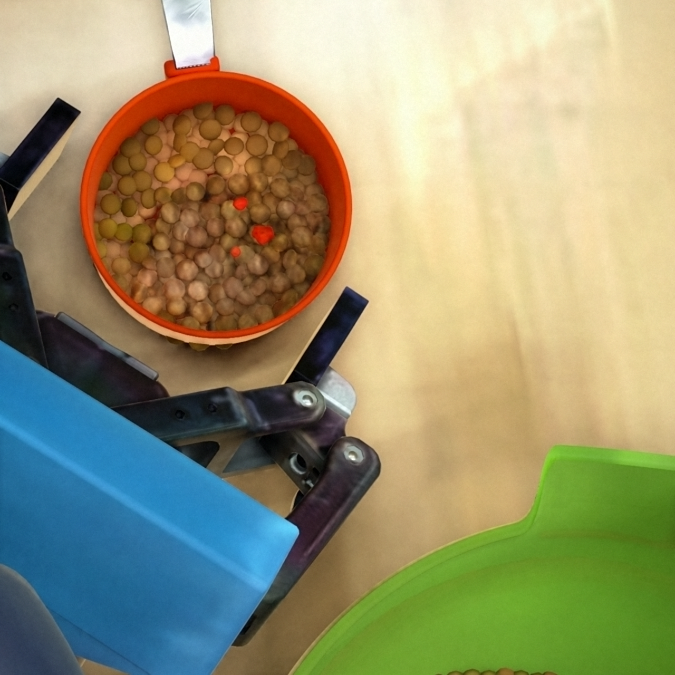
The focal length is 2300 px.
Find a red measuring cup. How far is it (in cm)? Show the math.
Position in the image: (200, 71)
Opposite edges: (156, 332), (272, 83)
Apparent size = √((272 - 156)² + (332 - 83)²) = 275 px
Real size ≈ 7.5 cm
Distance from the camera = focal length · real size / apparent size = 2300 · 7.5 / 275 = 62.7 cm
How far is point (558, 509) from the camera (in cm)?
58.3
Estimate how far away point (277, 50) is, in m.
0.661
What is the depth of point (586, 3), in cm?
67.1
